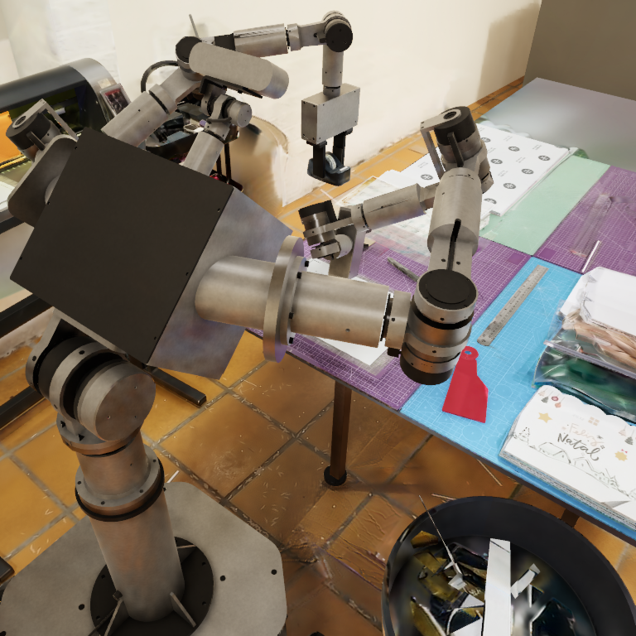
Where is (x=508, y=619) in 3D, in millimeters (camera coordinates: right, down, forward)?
(312, 492, 1016)

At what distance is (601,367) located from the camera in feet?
3.584

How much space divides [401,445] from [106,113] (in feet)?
4.292

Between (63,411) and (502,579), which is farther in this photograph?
(502,579)

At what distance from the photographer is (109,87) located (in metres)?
1.560

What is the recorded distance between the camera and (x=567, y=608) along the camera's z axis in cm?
111.4

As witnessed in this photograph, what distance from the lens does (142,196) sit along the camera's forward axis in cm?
81.7

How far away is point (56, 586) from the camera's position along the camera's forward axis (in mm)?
1303

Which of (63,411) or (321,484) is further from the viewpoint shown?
(321,484)

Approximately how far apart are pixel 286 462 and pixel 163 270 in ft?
4.218

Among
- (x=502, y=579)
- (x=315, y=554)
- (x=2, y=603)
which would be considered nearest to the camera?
(x=502, y=579)

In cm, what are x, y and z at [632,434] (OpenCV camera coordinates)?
(50.6, 18.7, 100.0)

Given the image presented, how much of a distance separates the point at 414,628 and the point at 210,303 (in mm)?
712

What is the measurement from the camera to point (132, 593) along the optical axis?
1.169 metres

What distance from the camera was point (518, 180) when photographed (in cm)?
170.7

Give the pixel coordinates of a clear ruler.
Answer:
(583, 226)

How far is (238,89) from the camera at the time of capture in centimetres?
88.7

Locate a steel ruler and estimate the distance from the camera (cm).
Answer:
(532,281), 135.6 cm

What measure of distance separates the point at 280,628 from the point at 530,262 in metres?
0.949
